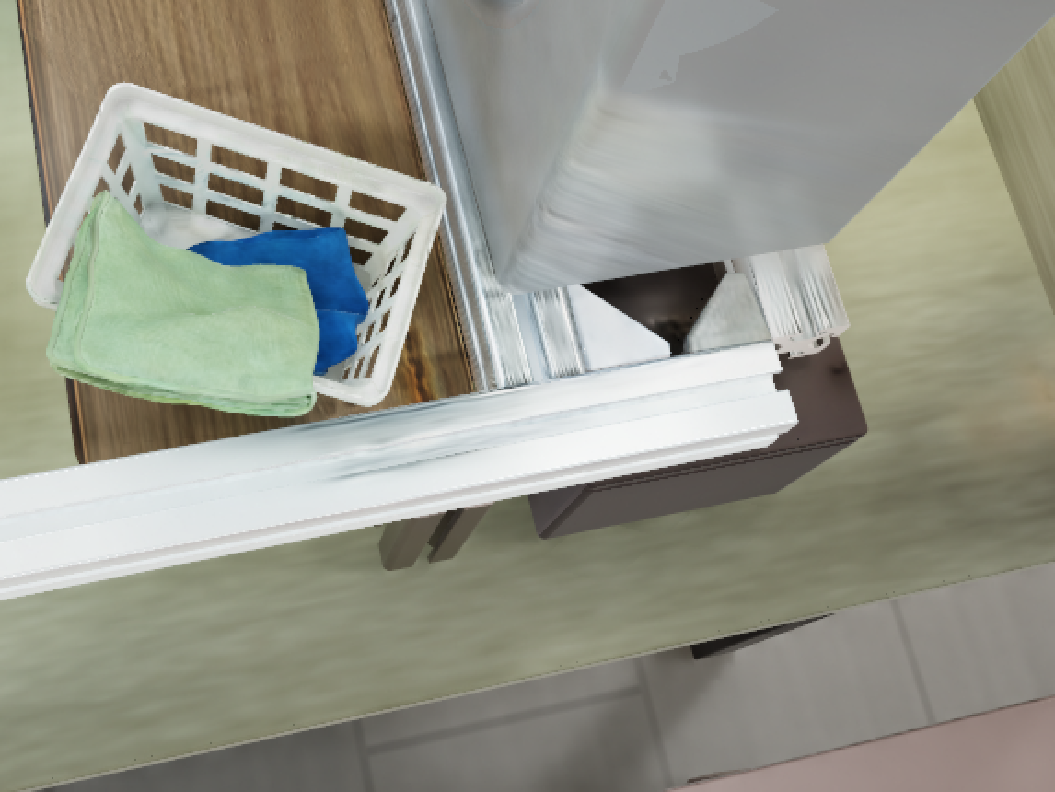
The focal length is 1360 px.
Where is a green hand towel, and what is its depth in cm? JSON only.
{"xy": [223, 332], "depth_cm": 52.2}
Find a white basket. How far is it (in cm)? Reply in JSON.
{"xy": [358, 175], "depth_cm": 57.0}
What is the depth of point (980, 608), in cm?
152.9
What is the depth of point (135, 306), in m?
0.520
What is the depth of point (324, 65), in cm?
64.8
